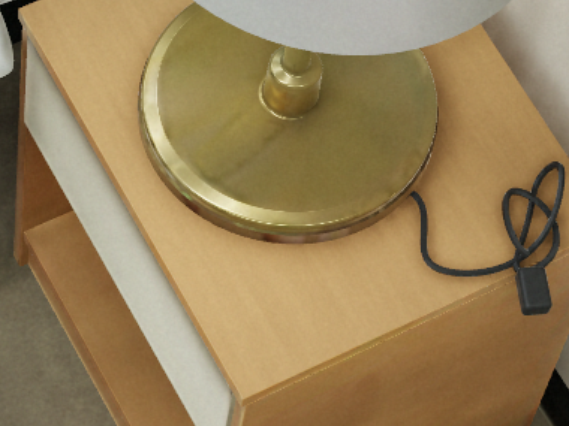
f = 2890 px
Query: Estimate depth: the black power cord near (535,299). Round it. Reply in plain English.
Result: About 231 centimeters.
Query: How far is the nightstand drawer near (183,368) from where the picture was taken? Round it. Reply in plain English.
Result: I'd estimate 238 centimeters.
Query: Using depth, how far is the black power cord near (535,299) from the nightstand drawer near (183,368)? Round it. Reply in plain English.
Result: It's about 30 centimeters.
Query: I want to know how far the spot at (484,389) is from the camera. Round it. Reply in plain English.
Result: About 255 centimeters.
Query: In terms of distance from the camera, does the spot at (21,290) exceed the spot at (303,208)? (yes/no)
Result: yes
